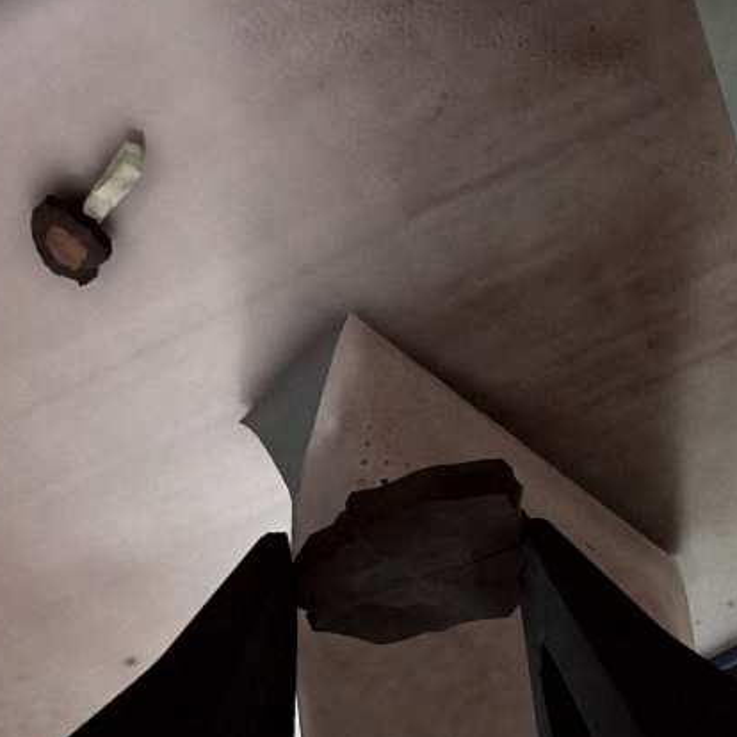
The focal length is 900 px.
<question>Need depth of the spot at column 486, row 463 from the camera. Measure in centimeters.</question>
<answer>10.3 cm</answer>
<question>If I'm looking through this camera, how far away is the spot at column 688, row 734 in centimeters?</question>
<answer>6.4 cm</answer>
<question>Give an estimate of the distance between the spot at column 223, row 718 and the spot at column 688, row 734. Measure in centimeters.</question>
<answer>3.6 cm</answer>
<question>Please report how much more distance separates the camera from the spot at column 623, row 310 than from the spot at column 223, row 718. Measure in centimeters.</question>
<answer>21.3 cm</answer>
